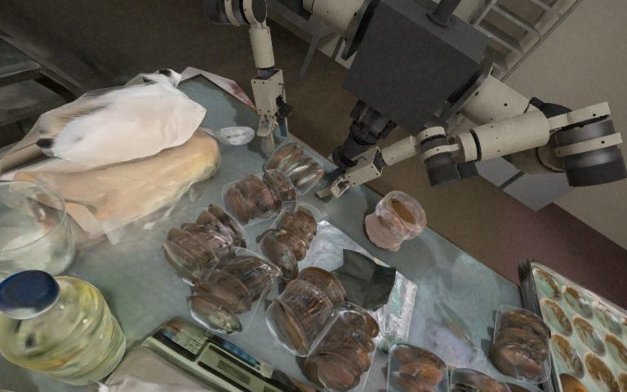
Looking at the surface at 559,280 and the surface at 343,302, the one further back is the surface at 559,280.
The surface at 602,130 and the surface at 343,302 sit about 21.2in from each other.
The camera is separated from the surface at 457,314 by 27.8in.
